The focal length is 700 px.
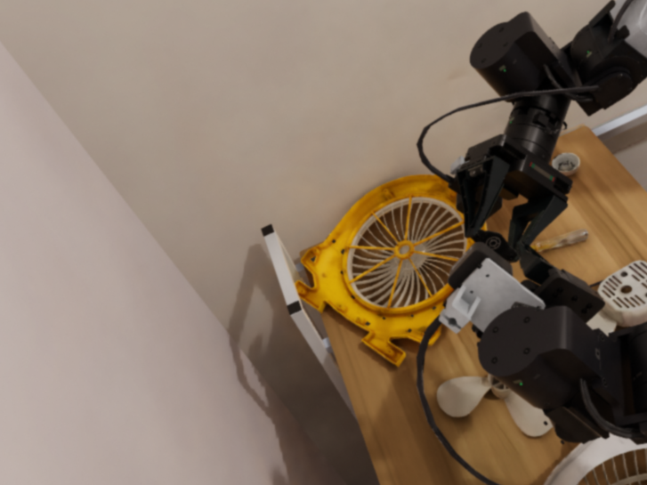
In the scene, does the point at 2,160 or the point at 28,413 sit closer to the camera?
the point at 28,413

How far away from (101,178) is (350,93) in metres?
0.337

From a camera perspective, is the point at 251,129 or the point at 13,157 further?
the point at 251,129

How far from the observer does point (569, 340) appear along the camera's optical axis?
466 mm

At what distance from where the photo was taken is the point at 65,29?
2.594ft

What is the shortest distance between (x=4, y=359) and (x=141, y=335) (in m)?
0.286

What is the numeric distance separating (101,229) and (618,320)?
0.614 metres

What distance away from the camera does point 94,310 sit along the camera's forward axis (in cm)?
68.2

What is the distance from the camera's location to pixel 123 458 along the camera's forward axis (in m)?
0.589

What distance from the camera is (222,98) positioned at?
0.896 m

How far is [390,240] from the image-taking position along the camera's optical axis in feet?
3.434

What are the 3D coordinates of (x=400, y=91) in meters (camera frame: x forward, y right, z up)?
(0.960, 0.104, 0.202)

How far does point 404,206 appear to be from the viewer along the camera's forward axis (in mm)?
1082

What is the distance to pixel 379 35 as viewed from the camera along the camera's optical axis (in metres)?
0.897

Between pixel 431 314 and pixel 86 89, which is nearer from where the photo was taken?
pixel 86 89

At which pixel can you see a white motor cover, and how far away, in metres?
[645,313], 0.807 metres

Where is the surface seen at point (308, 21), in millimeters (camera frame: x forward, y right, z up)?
(860, -17, 261)

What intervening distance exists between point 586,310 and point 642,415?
5.40 inches
